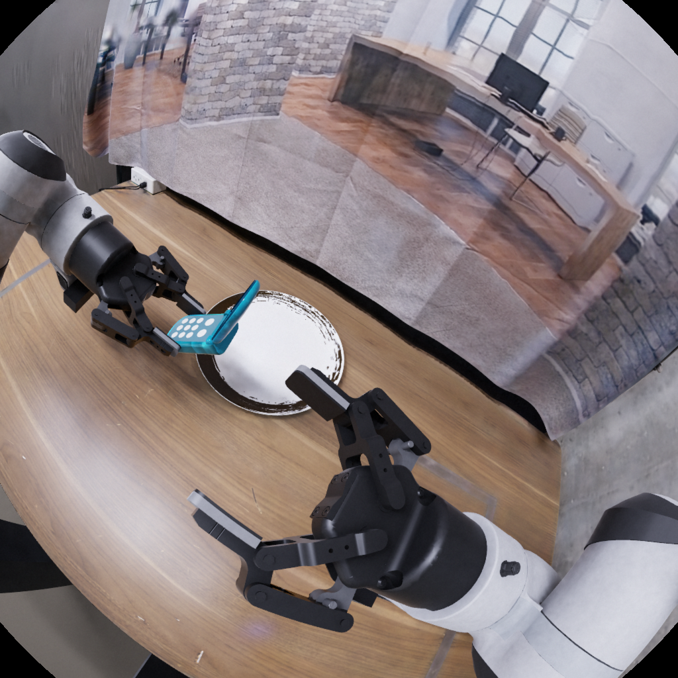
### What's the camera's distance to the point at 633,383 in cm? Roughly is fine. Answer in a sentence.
The distance between the camera and the point at 633,383 comes out to 36 centimeters.

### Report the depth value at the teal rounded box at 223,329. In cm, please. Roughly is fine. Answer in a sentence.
The teal rounded box at 223,329 is at a depth of 27 centimeters.

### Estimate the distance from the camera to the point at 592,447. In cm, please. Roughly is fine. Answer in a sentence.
Seen from the camera, the point at 592,447 lies at a depth of 52 centimeters.

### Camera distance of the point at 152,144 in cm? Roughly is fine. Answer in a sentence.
The distance from the camera to the point at 152,144 is 59 centimeters.

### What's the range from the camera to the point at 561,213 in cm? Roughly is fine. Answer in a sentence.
In camera coordinates, the point at 561,213 has a depth of 34 centimeters.

